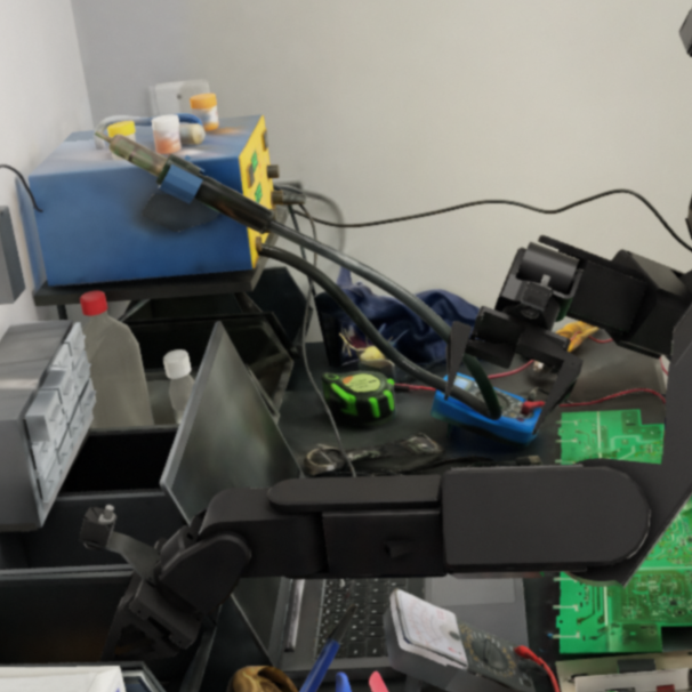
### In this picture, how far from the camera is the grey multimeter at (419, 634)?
Approx. 134 centimeters

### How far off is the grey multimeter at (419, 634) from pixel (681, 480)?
Approx. 27 centimeters

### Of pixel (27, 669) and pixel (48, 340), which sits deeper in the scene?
Pixel (48, 340)

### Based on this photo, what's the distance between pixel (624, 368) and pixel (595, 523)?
Approx. 81 centimeters

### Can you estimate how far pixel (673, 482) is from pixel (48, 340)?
Approx. 71 centimeters

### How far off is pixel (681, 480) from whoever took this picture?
Approx. 124 centimeters

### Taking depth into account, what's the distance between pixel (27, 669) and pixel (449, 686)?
Approx. 37 centimeters

